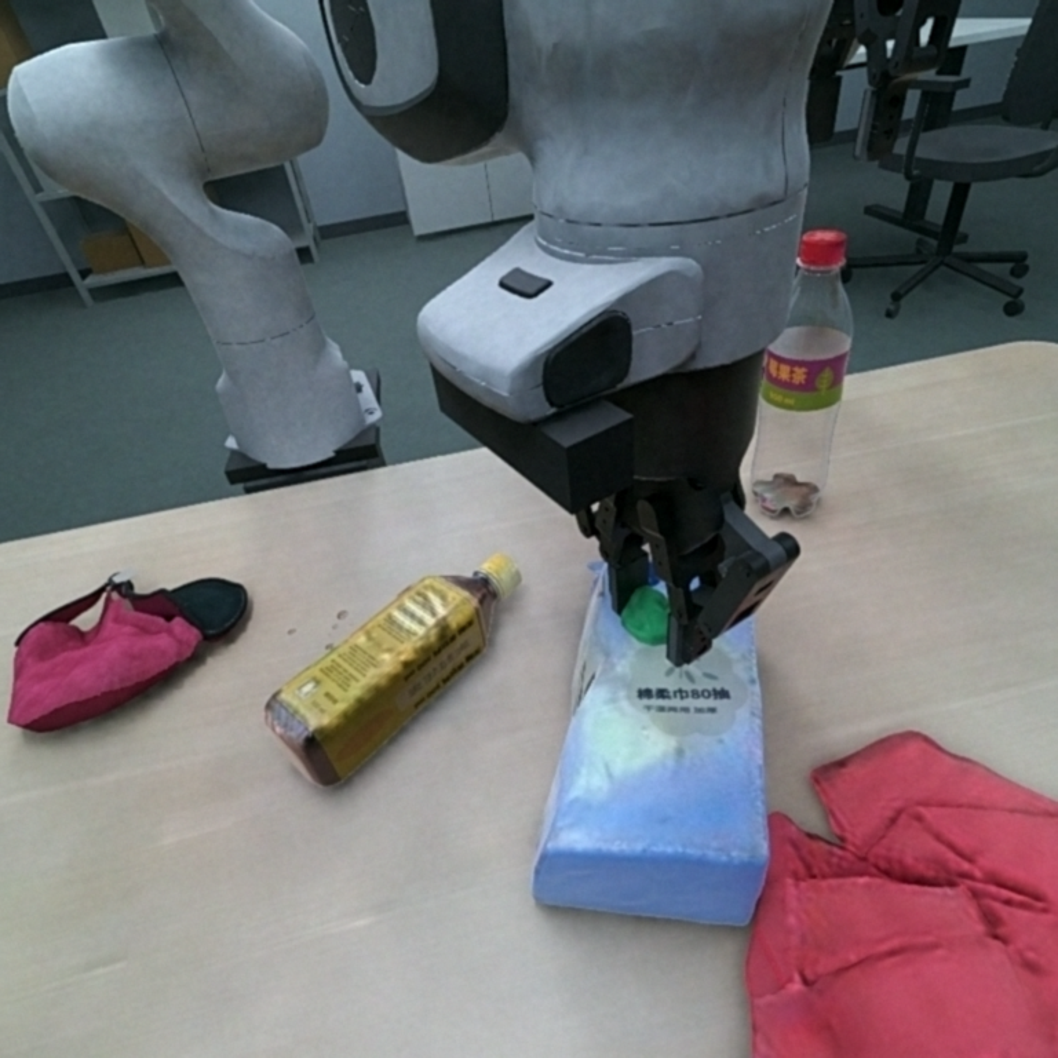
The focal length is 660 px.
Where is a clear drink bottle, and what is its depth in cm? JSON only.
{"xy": [809, 423], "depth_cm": 52.1}
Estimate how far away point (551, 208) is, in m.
0.20
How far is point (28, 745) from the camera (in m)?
0.49
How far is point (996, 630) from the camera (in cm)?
47.2
